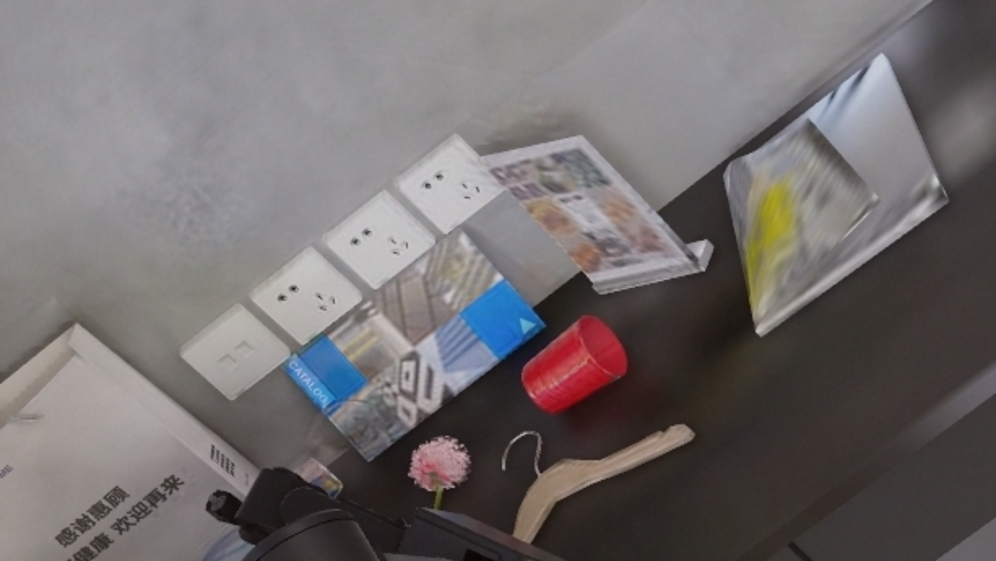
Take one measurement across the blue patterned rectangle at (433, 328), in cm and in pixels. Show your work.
Physical size ≈ 24.9 cm
Edge pixels: (325, 413), (502, 276)
Size in pixels = √((502 - 325)² + (413 - 276)²) = 224 px
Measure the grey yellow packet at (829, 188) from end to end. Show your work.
Physical size ≈ 22.5 cm
Edge pixels: (739, 254), (916, 127)
Size in pixels = √((916 - 739)² + (254 - 127)²) = 218 px
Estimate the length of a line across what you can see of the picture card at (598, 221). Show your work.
Physical size ≈ 22.4 cm
Edge pixels: (511, 149), (667, 279)
Size in pixels = √((667 - 511)² + (279 - 149)²) = 203 px
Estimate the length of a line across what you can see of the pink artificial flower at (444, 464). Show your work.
Physical size ≈ 6.7 cm
Edge pixels: (418, 486), (465, 448)
Size in pixels = √((465 - 418)² + (486 - 448)²) = 60 px
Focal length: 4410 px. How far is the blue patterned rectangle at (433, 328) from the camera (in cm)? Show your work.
Distance = focal length · physical size / size in pixels = 4410 · 24.9 / 224 = 490.2 cm
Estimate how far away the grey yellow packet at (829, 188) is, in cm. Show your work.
Distance = focal length · physical size / size in pixels = 4410 · 22.5 / 218 = 455.2 cm
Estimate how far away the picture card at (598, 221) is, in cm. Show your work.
Distance = focal length · physical size / size in pixels = 4410 · 22.4 / 203 = 486.6 cm
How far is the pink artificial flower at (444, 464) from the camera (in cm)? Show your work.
Distance = focal length · physical size / size in pixels = 4410 · 6.7 / 60 = 492.4 cm
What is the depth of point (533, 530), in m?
4.50
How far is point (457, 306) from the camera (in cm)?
472.5
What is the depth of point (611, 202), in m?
4.57
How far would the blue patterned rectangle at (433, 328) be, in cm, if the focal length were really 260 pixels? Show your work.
Distance = focal length · physical size / size in pixels = 260 · 24.9 / 224 = 28.9 cm
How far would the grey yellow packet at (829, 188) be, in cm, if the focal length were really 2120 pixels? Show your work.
Distance = focal length · physical size / size in pixels = 2120 · 22.5 / 218 = 218.8 cm
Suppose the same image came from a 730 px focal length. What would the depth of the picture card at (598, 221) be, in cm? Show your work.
Distance = focal length · physical size / size in pixels = 730 · 22.4 / 203 = 80.6 cm
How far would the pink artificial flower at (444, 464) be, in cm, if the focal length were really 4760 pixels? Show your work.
Distance = focal length · physical size / size in pixels = 4760 · 6.7 / 60 = 531.5 cm
